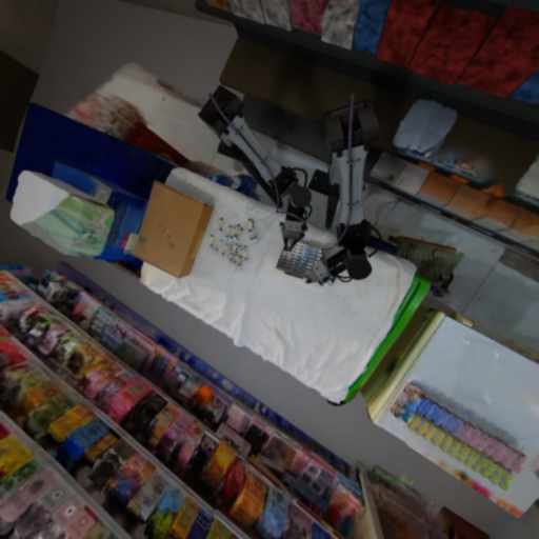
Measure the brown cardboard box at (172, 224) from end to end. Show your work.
Physical span ≈ 36.5 cm
Edge pixels: (157, 268), (184, 193)
Span in the image = √((184 − 157)² + (268 − 193)²) = 80 px
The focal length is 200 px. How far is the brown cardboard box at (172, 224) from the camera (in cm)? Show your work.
Depth = focal length × physical span / span in the image = 200 × 36.5 / 80 = 91.2 cm
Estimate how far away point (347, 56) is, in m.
0.91
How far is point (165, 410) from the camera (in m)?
1.40
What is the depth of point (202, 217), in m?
0.89
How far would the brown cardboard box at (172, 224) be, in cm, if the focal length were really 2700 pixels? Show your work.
Depth = focal length × physical span / span in the image = 2700 × 36.5 / 80 = 1231.9 cm
